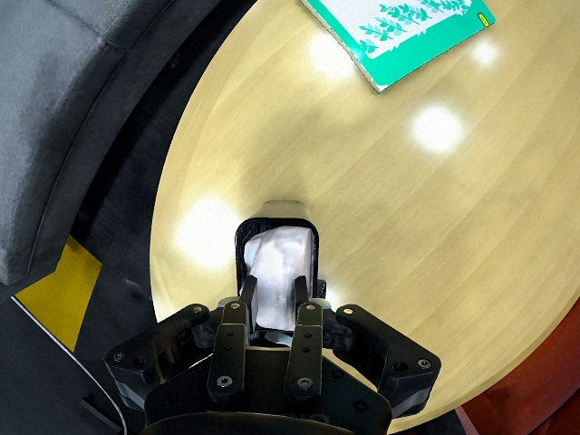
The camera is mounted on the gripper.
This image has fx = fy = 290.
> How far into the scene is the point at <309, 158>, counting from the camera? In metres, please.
0.31
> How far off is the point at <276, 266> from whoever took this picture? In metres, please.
0.17
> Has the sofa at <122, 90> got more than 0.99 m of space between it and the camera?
no
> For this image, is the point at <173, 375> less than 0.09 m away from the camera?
no
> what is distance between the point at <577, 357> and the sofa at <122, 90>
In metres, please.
1.56
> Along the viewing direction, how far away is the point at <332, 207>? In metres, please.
0.32
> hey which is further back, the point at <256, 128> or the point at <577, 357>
point at <577, 357>
